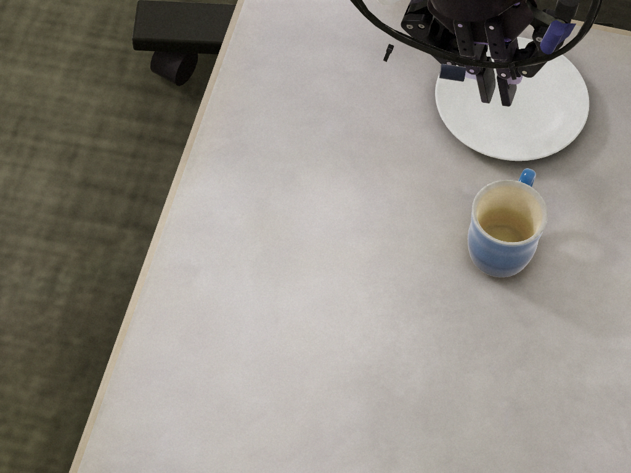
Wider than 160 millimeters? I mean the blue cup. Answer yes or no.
no
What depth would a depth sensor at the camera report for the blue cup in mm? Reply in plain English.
Along the camera's viewing axis, the blue cup is 1194 millimeters out.
